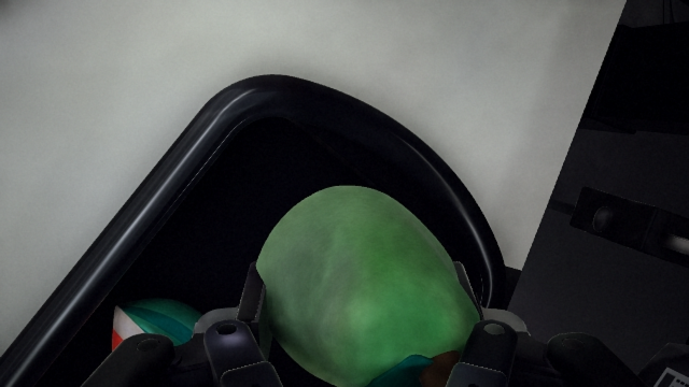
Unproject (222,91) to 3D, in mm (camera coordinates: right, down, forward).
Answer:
(-44, -37, 221)

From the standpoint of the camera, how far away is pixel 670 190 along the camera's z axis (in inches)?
49.51

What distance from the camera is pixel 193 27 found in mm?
240

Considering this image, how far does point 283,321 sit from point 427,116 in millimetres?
134

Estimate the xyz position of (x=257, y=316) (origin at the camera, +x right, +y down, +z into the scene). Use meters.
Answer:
(-0.024, 0.034, 0.166)

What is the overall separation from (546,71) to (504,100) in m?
0.025

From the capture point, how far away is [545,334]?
1.239m

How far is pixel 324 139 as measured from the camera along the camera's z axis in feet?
0.774

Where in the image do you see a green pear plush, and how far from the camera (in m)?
[395, 317], 0.147 m

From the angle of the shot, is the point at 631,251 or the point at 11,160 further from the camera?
the point at 631,251

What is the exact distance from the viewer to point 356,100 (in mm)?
234

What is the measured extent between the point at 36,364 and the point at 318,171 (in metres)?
0.129

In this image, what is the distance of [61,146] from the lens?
23.5cm

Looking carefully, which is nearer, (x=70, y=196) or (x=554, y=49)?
(x=70, y=196)

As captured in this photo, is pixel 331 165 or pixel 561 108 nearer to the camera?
pixel 331 165

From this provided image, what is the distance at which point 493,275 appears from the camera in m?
0.259

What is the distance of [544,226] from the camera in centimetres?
119.3

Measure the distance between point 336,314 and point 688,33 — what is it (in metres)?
0.395
